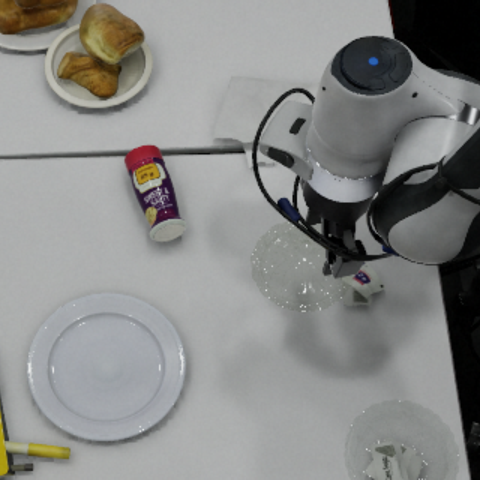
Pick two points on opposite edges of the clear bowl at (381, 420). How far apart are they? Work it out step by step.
Actual size: about 12.1 cm
Opposite edges: (345, 439), (454, 439)
Apparent size = 454 - 345 = 109 px
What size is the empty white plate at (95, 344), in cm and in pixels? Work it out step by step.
Actual size: about 18.9 cm
Opposite edges: (27, 366), (185, 366)
Apparent size = 185 - 27 = 158 px
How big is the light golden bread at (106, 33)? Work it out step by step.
Actual size: about 8.6 cm
Opposite edges: (85, 12), (128, 55)
Apparent size = sqrt((128 - 85)^2 + (55 - 12)^2) = 61 px
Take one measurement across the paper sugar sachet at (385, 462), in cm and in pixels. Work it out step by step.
Actual size: about 3.2 cm
Opposite edges: (375, 465), (403, 458)
Apparent size = sqrt((403 - 375)^2 + (465 - 458)^2) = 29 px
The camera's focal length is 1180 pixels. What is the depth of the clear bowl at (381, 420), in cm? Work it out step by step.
Depth = focal length * actual size / apparent size = 1180 * 12.1 / 109 = 131.0 cm
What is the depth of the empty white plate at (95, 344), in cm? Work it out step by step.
Depth = focal length * actual size / apparent size = 1180 * 18.9 / 158 = 141.2 cm
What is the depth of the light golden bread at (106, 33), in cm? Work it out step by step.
Depth = focal length * actual size / apparent size = 1180 * 8.6 / 61 = 166.4 cm
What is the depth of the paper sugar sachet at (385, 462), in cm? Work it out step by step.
Depth = focal length * actual size / apparent size = 1180 * 3.2 / 29 = 130.2 cm
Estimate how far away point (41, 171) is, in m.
1.558
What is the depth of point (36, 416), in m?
1.392
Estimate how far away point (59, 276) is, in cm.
148.1
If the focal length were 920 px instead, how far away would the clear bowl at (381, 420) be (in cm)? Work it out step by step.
Depth = focal length * actual size / apparent size = 920 * 12.1 / 109 = 102.1 cm
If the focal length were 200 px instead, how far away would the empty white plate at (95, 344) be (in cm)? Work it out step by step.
Depth = focal length * actual size / apparent size = 200 * 18.9 / 158 = 23.9 cm
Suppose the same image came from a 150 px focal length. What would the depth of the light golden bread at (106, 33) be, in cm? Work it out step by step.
Depth = focal length * actual size / apparent size = 150 * 8.6 / 61 = 21.1 cm
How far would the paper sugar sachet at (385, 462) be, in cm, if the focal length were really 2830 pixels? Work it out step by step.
Depth = focal length * actual size / apparent size = 2830 * 3.2 / 29 = 312.3 cm
